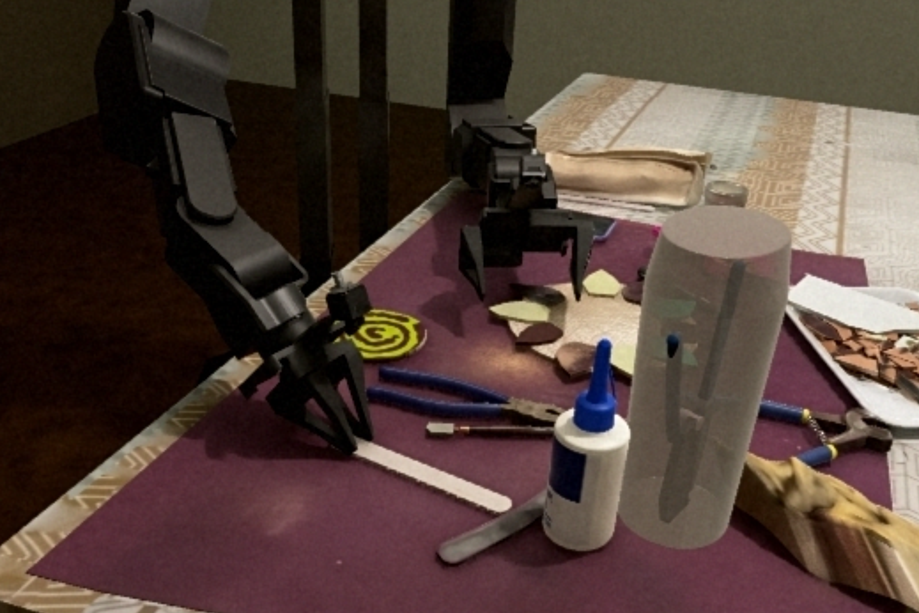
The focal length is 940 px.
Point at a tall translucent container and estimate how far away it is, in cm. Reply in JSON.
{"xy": [677, 493], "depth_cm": 70.1}
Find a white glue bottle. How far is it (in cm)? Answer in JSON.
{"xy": [576, 527], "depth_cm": 70.4}
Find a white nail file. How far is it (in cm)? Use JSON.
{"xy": [503, 504], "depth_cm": 75.5}
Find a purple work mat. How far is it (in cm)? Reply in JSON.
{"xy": [307, 504], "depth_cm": 74.9}
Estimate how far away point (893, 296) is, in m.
1.153
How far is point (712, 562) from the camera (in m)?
0.718
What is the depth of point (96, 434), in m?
2.054
